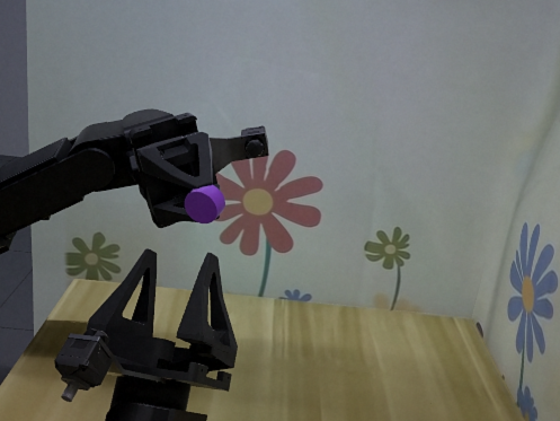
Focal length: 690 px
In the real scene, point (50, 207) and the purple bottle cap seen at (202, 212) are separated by 22.4 centimetres, point to point.
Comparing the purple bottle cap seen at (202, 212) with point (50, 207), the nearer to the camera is the purple bottle cap seen at (202, 212).
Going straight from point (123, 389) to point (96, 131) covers 32.2 centimetres.
